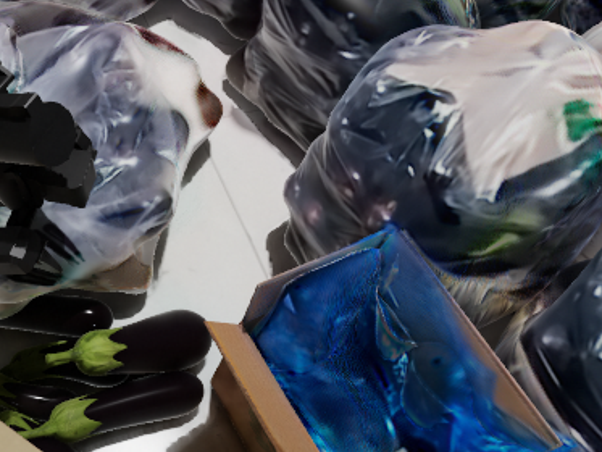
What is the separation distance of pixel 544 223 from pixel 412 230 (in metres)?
0.174

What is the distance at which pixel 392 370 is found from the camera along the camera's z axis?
90.9 centimetres

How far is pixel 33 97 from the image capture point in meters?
0.568

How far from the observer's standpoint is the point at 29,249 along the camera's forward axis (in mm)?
657

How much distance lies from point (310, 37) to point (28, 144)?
0.611 m

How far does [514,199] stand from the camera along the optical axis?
34.69 inches

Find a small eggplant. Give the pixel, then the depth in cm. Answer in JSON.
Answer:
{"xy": [0, 385], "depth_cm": 87.9}

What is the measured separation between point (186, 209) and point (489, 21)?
2.315ft

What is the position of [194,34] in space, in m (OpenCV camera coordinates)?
(-0.211, -0.377, 1.377)

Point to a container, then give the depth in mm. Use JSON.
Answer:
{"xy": [405, 386], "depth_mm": 889}

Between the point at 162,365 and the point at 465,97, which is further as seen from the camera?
the point at 162,365

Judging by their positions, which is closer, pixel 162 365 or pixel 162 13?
pixel 162 365

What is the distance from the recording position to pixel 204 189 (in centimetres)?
119.0

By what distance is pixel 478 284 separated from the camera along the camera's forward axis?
0.945 meters

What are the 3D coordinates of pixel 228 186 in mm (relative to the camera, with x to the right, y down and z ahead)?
(-126, -68, 1207)

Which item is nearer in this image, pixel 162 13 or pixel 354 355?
pixel 354 355

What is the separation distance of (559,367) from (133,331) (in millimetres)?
502

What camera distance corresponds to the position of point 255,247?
115.8cm

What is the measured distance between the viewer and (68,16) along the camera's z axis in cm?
109.7
